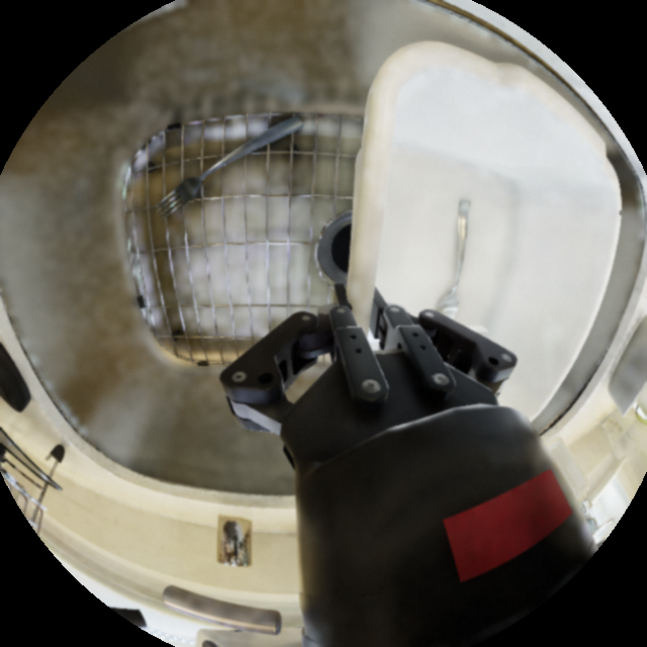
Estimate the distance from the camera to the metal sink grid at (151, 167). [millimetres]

213 millimetres.

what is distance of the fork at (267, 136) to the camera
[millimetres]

213 millimetres.

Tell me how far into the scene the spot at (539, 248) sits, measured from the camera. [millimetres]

237 millimetres.

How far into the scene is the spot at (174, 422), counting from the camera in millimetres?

292 millimetres.

